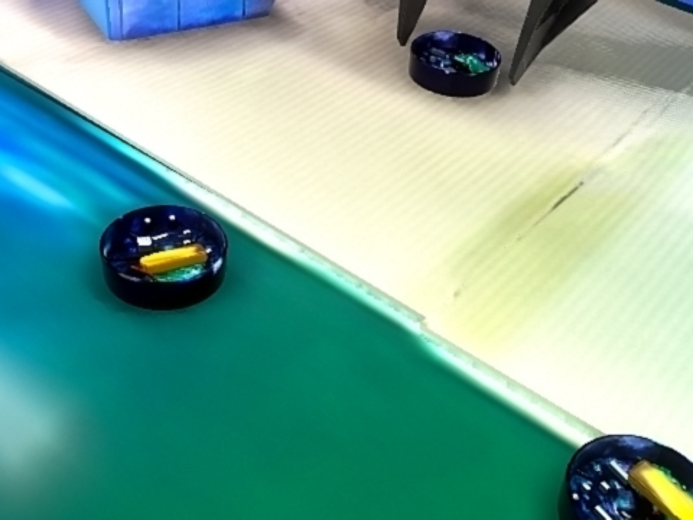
please estimate depth for the surface at (280, 184) Answer: 0.490 metres
I'm checking: the surface at (371, 345) further than 0.9 metres from the camera? (Y/N) Answer: N
If you measured from the camera, would the surface at (608, 474) or the surface at (692, 213) be closer? Answer: The surface at (608, 474)
How far is the surface at (81, 119) from where the picture was taken? Answer: 0.528 metres
How far is the surface at (77, 103) from me, looking through this camera? Answer: 0.531 metres
If I'm looking through this camera, how far away is the surface at (377, 137)? Answer: 0.533 metres
The surface at (692, 213) is how far from the surface at (377, 137)? Answer: 0.175 metres
